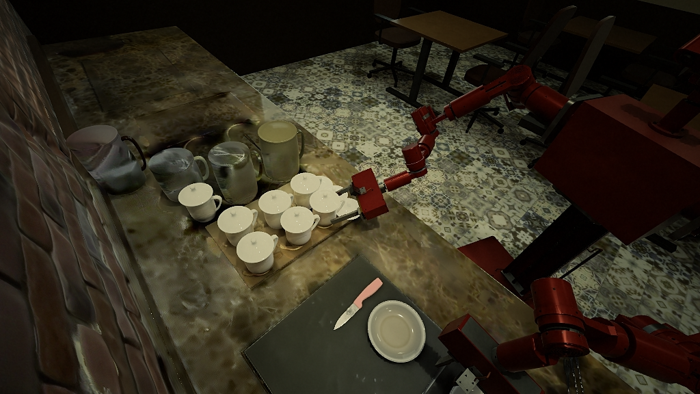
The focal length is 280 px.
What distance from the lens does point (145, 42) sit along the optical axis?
1787 millimetres

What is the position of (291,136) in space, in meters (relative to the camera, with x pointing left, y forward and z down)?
(0.200, 0.950, -0.207)

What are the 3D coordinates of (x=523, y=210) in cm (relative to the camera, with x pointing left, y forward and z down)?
(-135.8, 217.2, 10.4)

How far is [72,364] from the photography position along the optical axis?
329mm

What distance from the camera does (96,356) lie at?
382mm

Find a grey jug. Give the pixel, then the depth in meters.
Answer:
(100, 141), 0.826 meters

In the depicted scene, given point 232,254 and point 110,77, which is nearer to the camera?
point 232,254

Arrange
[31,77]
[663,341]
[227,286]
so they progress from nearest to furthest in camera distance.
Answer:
[663,341] < [227,286] < [31,77]

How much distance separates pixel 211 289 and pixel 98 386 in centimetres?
42.1

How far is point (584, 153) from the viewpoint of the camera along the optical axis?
28.62 inches

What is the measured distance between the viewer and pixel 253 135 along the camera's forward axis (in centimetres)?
123.5

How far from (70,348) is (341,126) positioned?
2563 mm

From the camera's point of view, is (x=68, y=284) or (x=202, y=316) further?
(x=202, y=316)

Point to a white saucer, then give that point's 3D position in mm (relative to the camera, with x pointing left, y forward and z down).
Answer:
[396,332], at (-119, 715, 348)

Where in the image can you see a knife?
(342, 321)

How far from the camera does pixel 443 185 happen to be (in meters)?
2.293

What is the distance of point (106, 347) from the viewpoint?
410 millimetres

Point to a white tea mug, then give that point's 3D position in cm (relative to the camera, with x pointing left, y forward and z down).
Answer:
(202,211), at (45.6, 85.8, 4.3)

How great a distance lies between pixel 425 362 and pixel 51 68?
2210mm

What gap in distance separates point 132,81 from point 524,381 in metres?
1.968

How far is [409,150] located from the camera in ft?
2.692
